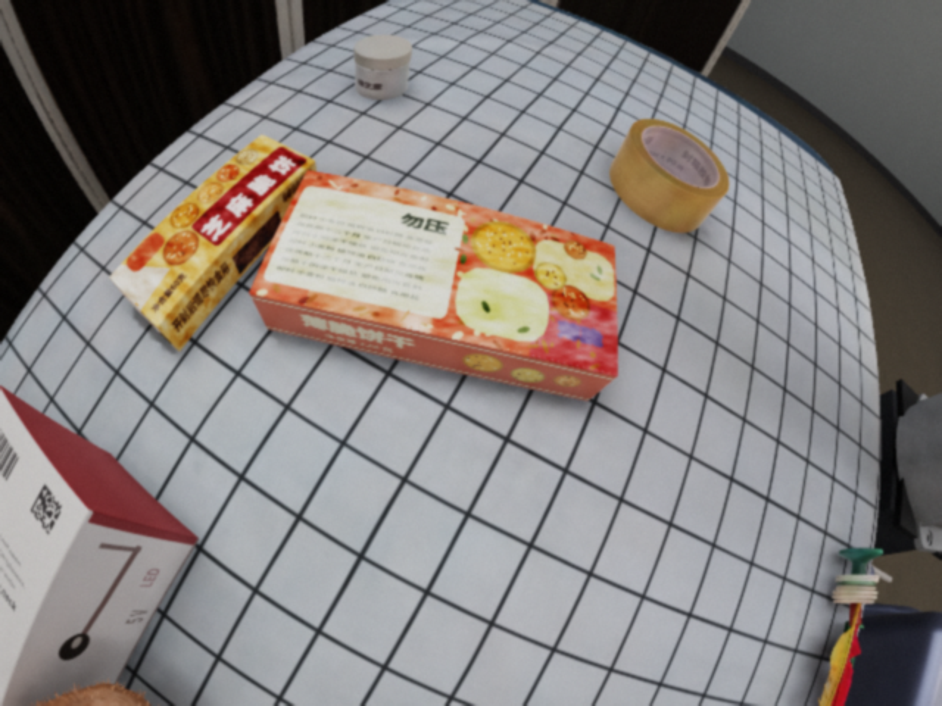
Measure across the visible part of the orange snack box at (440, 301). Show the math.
Actual size ~ 10.0 cm
Edge pixels: (426, 366), (463, 203)
Size in the image = sqrt((463 - 426)**2 + (366 - 203)**2) = 167 px
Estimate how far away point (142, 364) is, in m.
0.226
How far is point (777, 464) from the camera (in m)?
0.267
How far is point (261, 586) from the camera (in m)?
0.191
